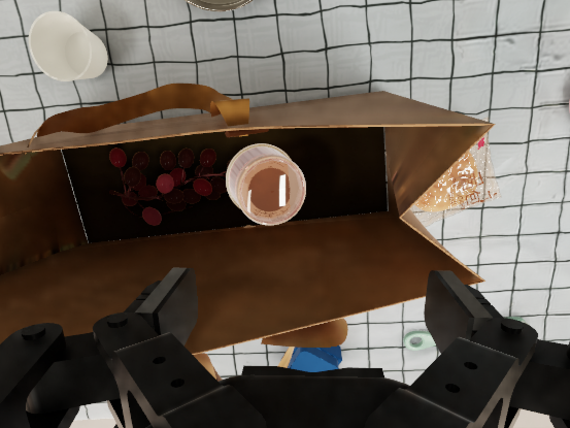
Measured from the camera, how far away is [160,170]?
50.1 cm

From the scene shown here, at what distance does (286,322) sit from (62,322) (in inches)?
6.25

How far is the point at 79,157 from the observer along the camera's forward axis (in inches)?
19.83

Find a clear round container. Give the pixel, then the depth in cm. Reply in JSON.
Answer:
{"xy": [256, 150], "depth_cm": 44.8}

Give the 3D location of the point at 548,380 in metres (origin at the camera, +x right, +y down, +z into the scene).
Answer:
(0.064, 0.040, 0.090)

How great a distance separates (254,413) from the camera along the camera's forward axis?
5.9cm

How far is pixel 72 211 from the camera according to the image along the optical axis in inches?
19.84

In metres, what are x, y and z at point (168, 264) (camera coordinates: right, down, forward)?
(-0.109, 0.050, 0.378)

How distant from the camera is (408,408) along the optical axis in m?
0.060

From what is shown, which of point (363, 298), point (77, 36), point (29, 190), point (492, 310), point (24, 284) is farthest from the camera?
point (77, 36)

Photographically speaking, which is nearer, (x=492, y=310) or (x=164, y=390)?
(x=164, y=390)

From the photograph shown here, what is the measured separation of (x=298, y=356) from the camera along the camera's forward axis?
0.485m

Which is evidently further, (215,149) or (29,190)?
(215,149)

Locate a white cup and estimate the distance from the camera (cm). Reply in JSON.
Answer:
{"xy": [53, 39], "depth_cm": 45.7}

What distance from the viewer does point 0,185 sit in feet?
1.266

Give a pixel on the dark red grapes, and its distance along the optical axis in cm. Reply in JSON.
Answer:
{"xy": [136, 183], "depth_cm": 47.3}

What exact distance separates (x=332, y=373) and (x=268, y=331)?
153mm

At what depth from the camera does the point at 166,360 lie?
0.078 metres

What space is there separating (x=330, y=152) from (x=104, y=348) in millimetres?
417

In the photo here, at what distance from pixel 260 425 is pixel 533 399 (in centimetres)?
7.6
